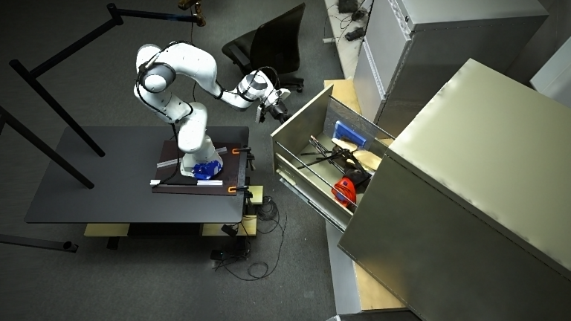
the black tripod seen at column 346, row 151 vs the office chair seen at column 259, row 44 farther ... office chair
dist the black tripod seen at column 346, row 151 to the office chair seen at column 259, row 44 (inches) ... 54.8
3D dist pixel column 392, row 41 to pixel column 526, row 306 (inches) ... 36.9
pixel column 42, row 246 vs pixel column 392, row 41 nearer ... pixel column 42, row 246
